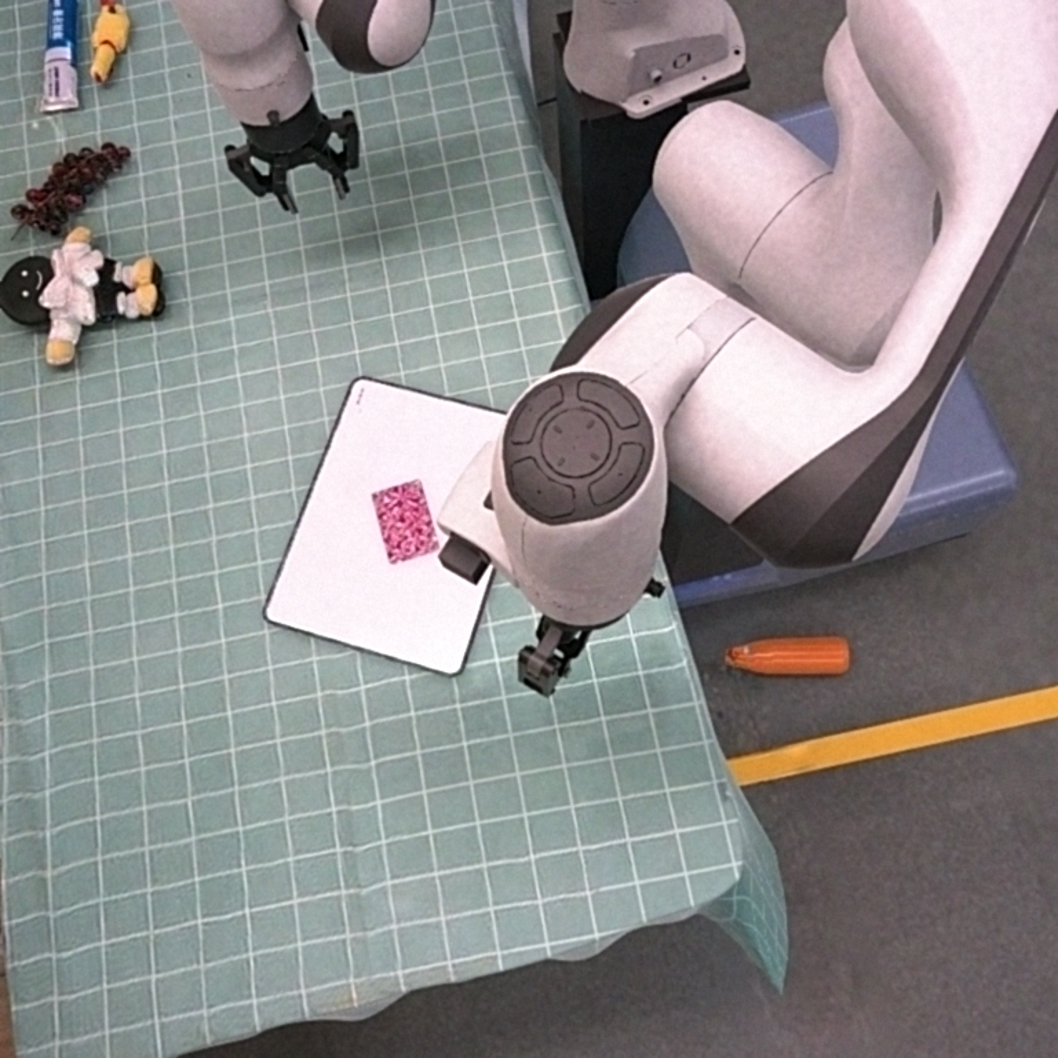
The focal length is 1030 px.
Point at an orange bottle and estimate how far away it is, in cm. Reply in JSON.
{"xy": [814, 661], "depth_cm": 173.1}
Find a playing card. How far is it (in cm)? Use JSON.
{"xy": [402, 503], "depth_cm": 112.0}
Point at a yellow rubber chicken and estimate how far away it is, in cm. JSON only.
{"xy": [110, 30], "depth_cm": 132.6}
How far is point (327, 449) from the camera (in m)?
1.148
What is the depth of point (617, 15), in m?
1.151
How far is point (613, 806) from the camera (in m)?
1.013
